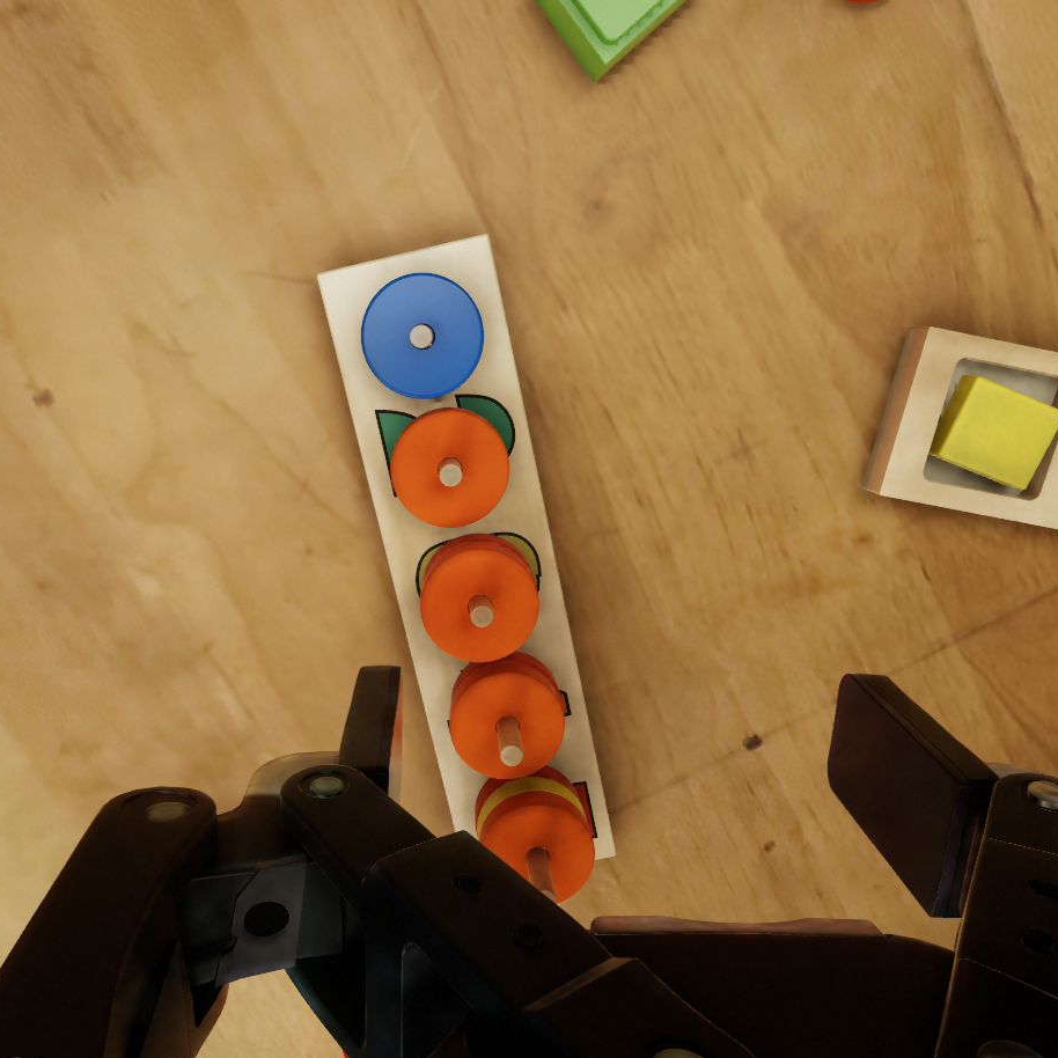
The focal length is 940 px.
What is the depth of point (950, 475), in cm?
30.6
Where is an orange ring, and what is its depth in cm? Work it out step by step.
Pixel: (499, 565)
Opposite edges: (479, 541), (479, 661)
Span in pixels = 661 - 541 = 120 px
Actual span ≈ 3.7 cm
Depth = focal length × actual span / span in pixels = 940 × 3.7 / 120 = 29.0 cm
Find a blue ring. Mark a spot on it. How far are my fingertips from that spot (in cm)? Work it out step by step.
Where the fingertips would meet: at (604, 696), depth ≈ 17.1 cm
Blue ring: at (425, 293), depth ≈ 27.3 cm
Ahead = object depth - fingertip depth = 27.3 - 17.1 = 10.2 cm
Right of the fingertips ≈ -3.5 cm
Down from the fingertips ≈ -10.2 cm
Straight-line distance = √(ahead² + right² + down²) = √(10.2² + (-3.5)² + (-10.2)²) = 14.8 cm
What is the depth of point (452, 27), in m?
0.28
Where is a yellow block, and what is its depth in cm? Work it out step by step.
Pixel: (1003, 441)
Opposite edges: (944, 411), (1045, 453)
Span in pixels = √((1045 - 944)² + (453 - 411)²) = 109 px
Actual span ≈ 3.3 cm
Depth = focal length × actual span / span in pixels = 940 × 3.3 / 109 = 28.5 cm
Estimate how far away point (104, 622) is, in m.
0.32
